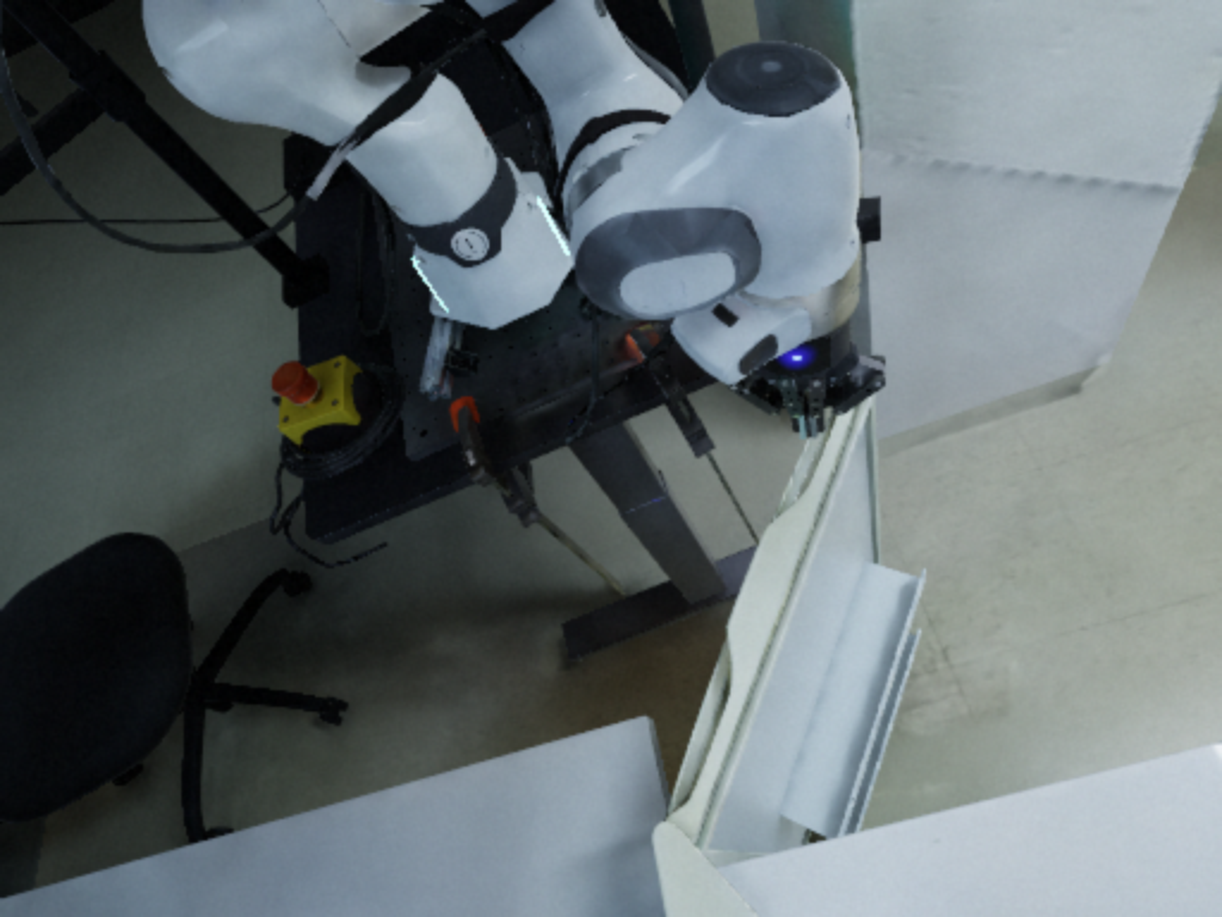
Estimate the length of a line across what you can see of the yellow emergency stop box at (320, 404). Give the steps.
Real span: about 10.6 cm
Edge pixels: (279, 409), (379, 399)
Span in the image = sqrt((379 - 279)^2 + (409 - 399)^2) = 100 px
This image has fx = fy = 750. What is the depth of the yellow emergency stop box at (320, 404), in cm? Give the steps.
Distance from the camera = focal length * real span / span in the image = 750 * 10.6 / 100 = 79.5 cm
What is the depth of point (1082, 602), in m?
1.340
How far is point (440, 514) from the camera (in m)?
1.877
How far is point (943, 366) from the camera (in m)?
1.399
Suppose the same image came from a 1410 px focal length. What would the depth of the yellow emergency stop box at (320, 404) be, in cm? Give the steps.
Distance from the camera = focal length * real span / span in the image = 1410 * 10.6 / 100 = 149.5 cm
